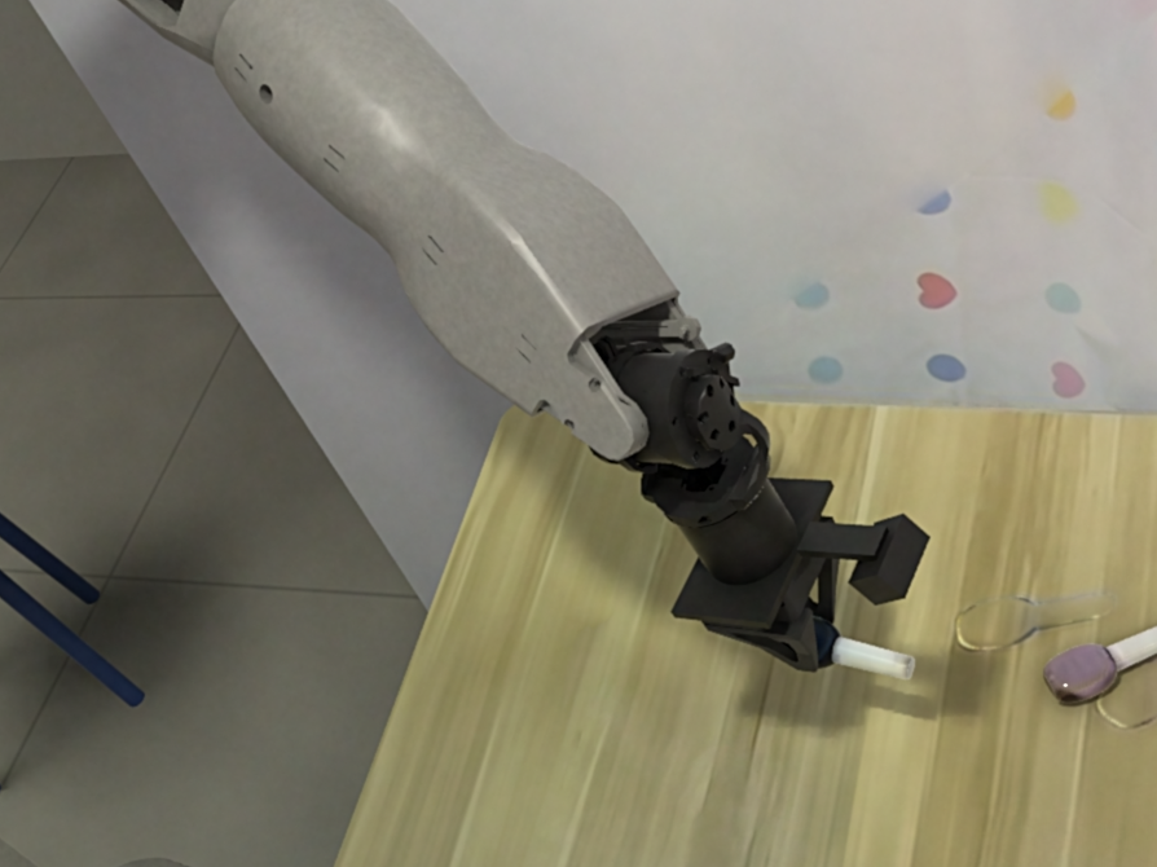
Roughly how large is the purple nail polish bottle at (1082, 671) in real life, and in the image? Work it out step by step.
Real size ≈ 4.4 cm
Edges: (1048, 689), (1112, 657)
Size in the image = √((1112 - 1048)² + (689 - 657)²) = 72 px
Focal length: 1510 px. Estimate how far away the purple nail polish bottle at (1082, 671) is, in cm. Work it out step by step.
Depth = focal length · real size / size in the image = 1510 · 4.4 / 72 = 92.3 cm
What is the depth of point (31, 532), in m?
2.421
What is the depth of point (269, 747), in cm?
204.4
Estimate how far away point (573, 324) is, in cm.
75.3
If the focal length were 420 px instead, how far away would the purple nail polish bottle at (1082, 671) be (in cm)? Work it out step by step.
Depth = focal length · real size / size in the image = 420 · 4.4 / 72 = 25.7 cm
